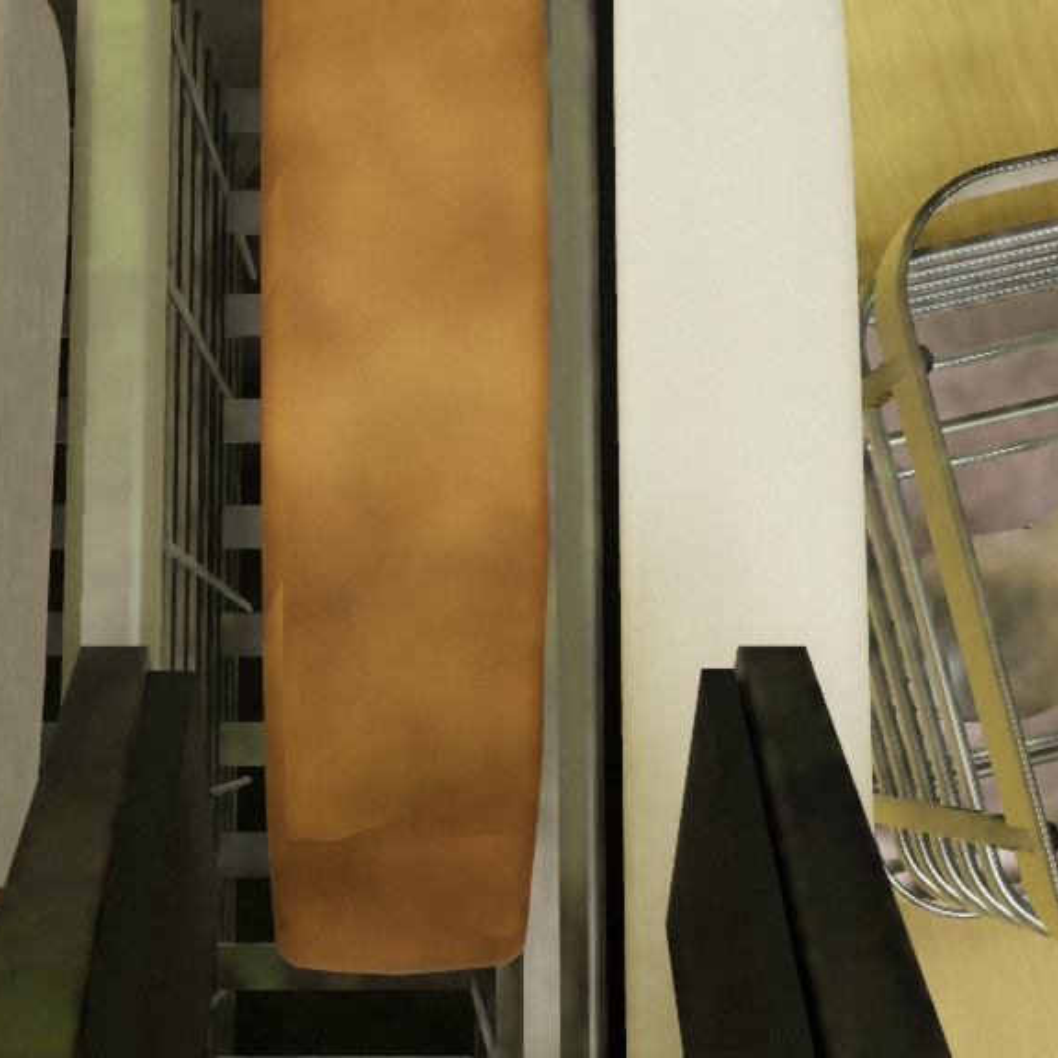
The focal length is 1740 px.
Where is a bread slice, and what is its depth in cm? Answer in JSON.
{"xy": [410, 807], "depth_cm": 9.9}
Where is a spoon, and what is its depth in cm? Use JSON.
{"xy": [1029, 581], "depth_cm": 27.7}
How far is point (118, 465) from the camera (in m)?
0.148
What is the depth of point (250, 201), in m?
0.207
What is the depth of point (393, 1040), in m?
0.248
